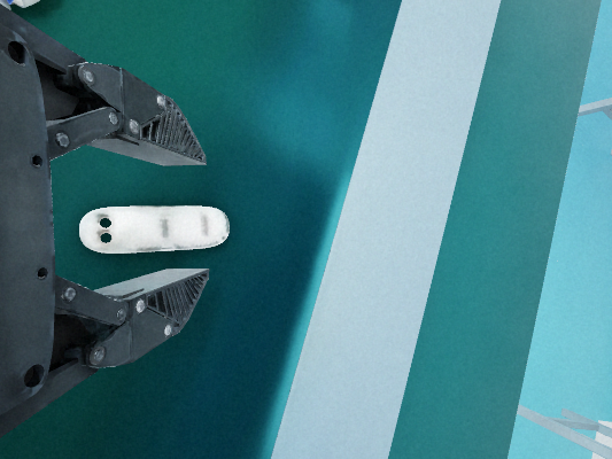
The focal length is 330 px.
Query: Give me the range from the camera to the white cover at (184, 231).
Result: 24.6 cm
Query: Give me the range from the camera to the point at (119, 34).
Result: 23.0 cm
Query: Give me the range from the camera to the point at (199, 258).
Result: 25.8 cm
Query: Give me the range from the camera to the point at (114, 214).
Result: 22.5 cm
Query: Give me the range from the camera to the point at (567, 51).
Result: 49.0 cm
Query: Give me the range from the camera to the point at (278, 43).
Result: 28.4 cm
